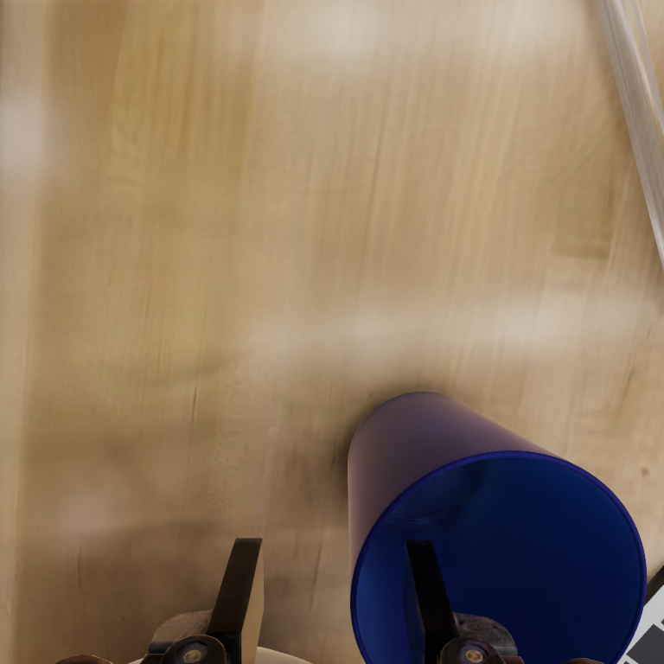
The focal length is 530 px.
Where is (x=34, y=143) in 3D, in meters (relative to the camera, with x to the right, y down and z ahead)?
(-0.115, -0.073, 0.204)

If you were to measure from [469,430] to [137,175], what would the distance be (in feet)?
0.516

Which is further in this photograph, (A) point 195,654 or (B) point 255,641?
(B) point 255,641

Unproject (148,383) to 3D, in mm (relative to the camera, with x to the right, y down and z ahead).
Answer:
(-77, 22, 222)

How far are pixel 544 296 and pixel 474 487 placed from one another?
3.53 inches

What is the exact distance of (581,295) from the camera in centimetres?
23.2

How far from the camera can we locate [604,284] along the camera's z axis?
232 millimetres

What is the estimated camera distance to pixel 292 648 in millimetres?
248

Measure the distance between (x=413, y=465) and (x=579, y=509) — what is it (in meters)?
0.063

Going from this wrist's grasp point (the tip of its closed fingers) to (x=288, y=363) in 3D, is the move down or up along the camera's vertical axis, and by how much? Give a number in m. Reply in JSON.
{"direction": "up", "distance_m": 0.053}

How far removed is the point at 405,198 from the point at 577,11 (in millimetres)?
101

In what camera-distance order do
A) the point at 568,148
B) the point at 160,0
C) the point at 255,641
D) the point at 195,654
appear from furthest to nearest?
1. the point at 568,148
2. the point at 160,0
3. the point at 255,641
4. the point at 195,654

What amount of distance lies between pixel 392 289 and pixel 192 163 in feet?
0.314

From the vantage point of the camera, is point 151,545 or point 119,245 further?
point 151,545

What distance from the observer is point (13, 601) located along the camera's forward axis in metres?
0.233

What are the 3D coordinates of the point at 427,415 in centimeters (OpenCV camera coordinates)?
(3.4, 2.9, 18.6)

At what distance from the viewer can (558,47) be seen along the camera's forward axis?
21.4cm

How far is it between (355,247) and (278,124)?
0.057 meters

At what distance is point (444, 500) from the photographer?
0.776 feet

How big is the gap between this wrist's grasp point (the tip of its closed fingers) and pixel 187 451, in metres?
0.105

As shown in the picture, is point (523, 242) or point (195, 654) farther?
point (523, 242)

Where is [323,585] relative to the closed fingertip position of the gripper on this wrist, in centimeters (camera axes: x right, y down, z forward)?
(-0.4, 5.1, 9.8)

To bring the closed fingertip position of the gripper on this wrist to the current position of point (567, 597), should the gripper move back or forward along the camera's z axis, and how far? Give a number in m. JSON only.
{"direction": "forward", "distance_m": 0.025}

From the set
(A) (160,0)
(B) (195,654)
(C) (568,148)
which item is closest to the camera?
(B) (195,654)

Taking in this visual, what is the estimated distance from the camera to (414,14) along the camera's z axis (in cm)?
20.8

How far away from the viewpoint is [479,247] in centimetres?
22.5

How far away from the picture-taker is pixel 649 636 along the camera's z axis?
25.5cm
